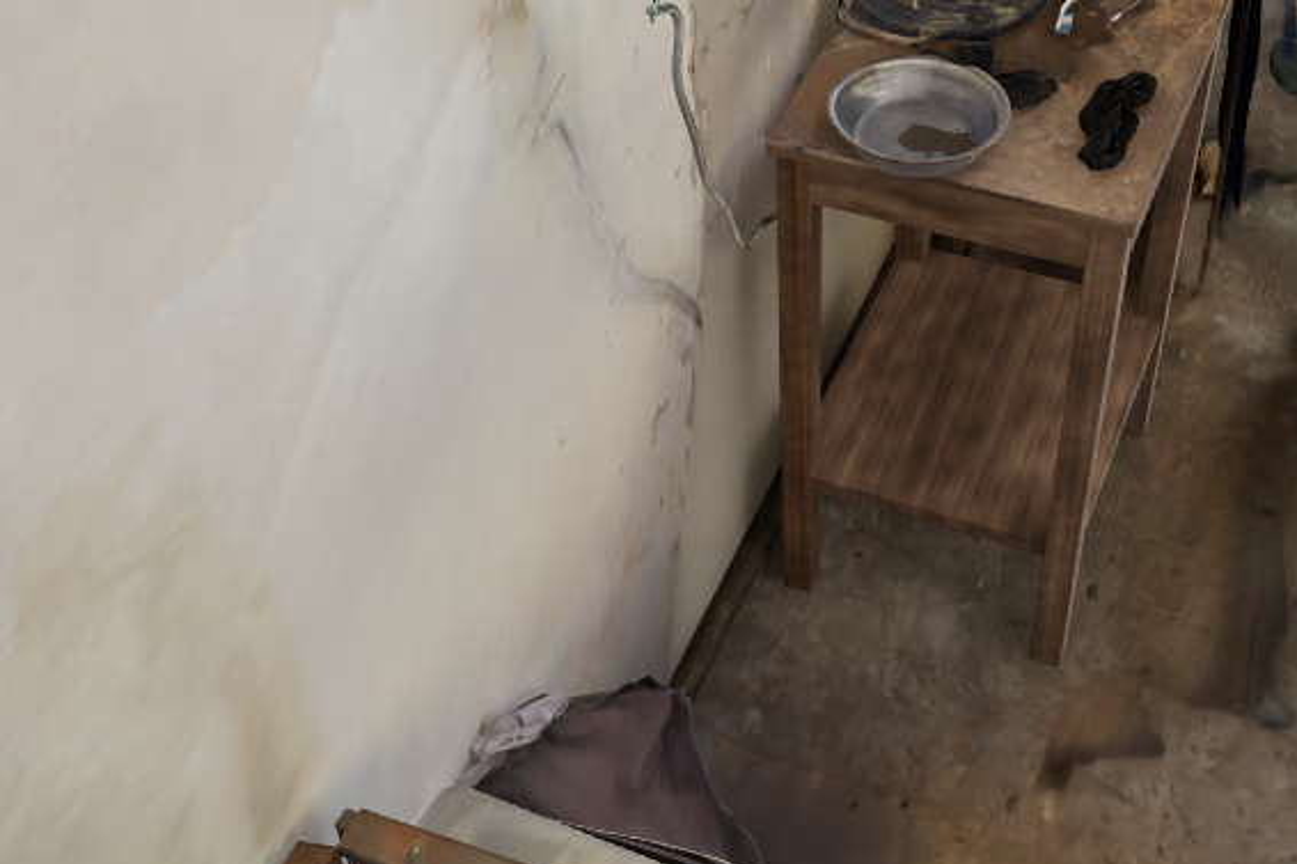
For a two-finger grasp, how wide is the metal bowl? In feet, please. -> ~0.6 ft
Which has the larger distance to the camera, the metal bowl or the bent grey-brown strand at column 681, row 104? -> the metal bowl
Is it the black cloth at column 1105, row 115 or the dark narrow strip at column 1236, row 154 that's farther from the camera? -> the dark narrow strip
